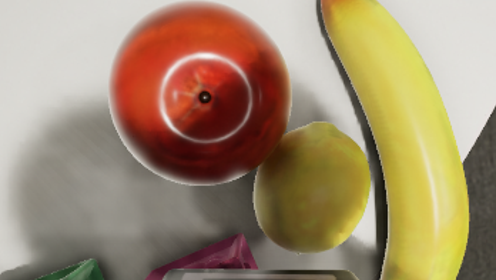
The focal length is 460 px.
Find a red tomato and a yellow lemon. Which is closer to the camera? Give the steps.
Red tomato: at (173, 82), depth ~ 15.8 cm
Yellow lemon: at (328, 165), depth ~ 18.6 cm
Comparison: 15.8 < 18.6
Closer to the camera: red tomato
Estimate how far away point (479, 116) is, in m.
0.235
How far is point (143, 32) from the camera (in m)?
0.162
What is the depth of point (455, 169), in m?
0.200
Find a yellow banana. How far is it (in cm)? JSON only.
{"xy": [436, 237], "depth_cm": 20.1}
